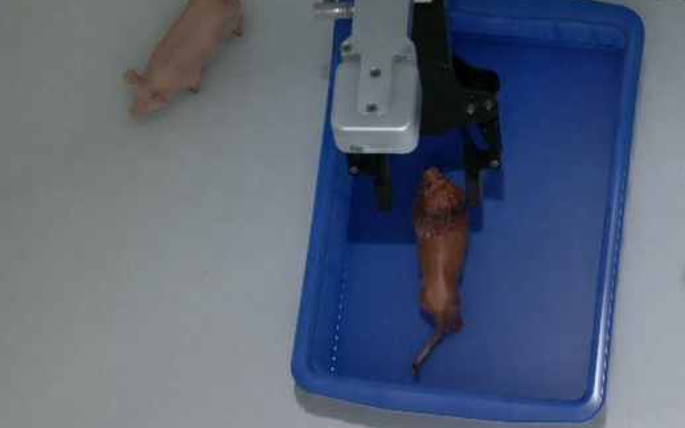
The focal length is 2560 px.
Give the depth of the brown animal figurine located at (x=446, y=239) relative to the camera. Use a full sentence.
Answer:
In this image, the depth of the brown animal figurine located at (x=446, y=239) is roughly 1.48 metres.
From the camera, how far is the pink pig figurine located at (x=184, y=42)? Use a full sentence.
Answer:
The camera is separated from the pink pig figurine located at (x=184, y=42) by 1.53 metres.
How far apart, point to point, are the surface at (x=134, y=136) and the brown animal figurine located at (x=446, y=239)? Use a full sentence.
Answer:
Measured point to point, the surface at (x=134, y=136) and the brown animal figurine located at (x=446, y=239) are 0.22 metres apart.
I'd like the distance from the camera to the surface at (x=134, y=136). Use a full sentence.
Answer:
The camera sees the surface at (x=134, y=136) at a depth of 1.58 metres.
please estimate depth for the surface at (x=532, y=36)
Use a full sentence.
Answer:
The surface at (x=532, y=36) lies at roughly 1.53 metres from the camera.
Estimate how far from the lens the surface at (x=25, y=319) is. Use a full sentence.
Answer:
As far as I can tell, the surface at (x=25, y=319) is 1.57 metres from the camera.
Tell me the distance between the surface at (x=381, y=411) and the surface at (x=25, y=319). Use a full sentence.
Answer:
Measured point to point, the surface at (x=381, y=411) and the surface at (x=25, y=319) are 0.23 metres apart.
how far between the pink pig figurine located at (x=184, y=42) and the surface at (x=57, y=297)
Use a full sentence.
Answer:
The straight-line distance between the pink pig figurine located at (x=184, y=42) and the surface at (x=57, y=297) is 0.18 metres.
